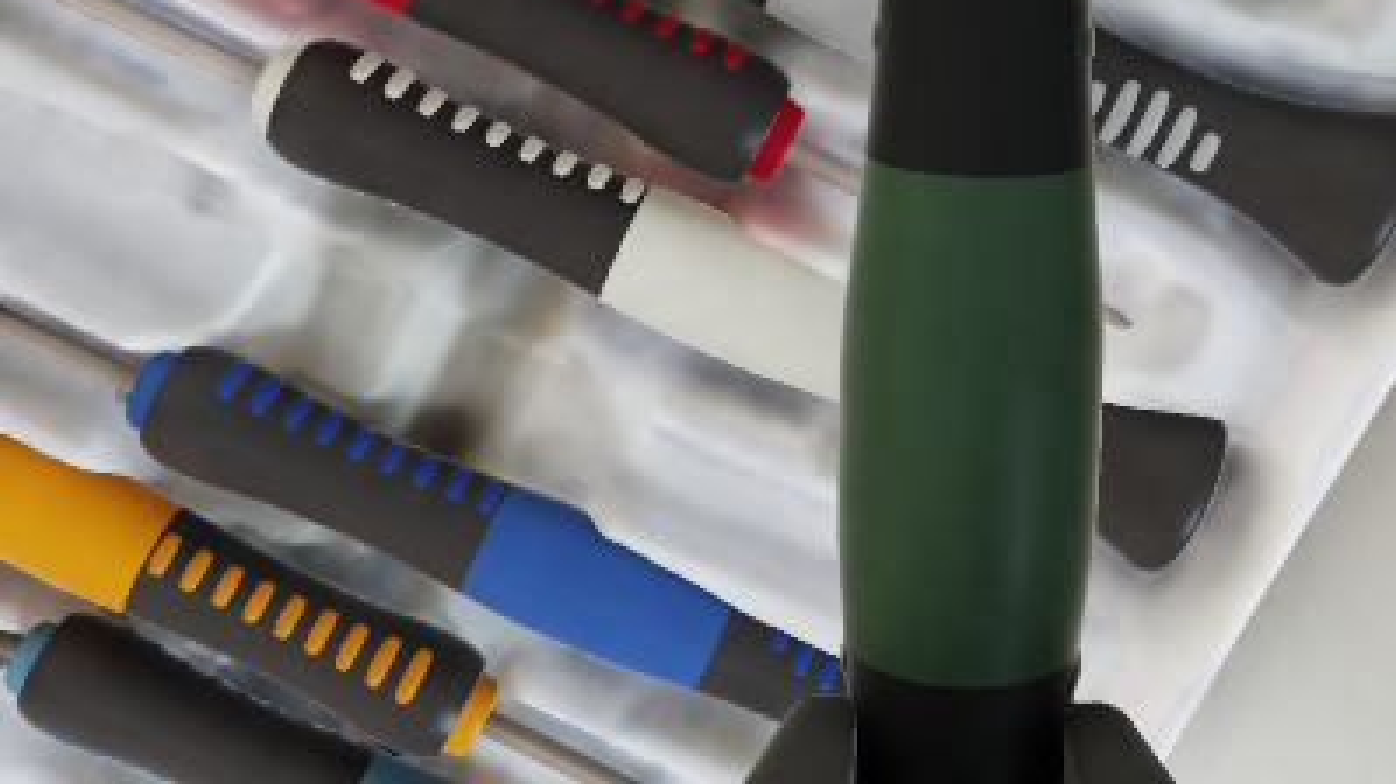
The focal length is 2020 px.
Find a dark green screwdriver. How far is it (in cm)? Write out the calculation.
Location: (995, 484)
Opposite edges: (846, 275), (1102, 284)
Size in pixels = √((1102 − 846)² + (284 − 275)²) = 256 px
Actual size ≈ 1.2 cm
Distance from the camera = focal length × actual size ÷ size in pixels = 2020 × 1.2 ÷ 256 = 9.5 cm
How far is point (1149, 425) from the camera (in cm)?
19.8
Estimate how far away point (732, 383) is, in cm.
20.8
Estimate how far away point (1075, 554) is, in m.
0.101
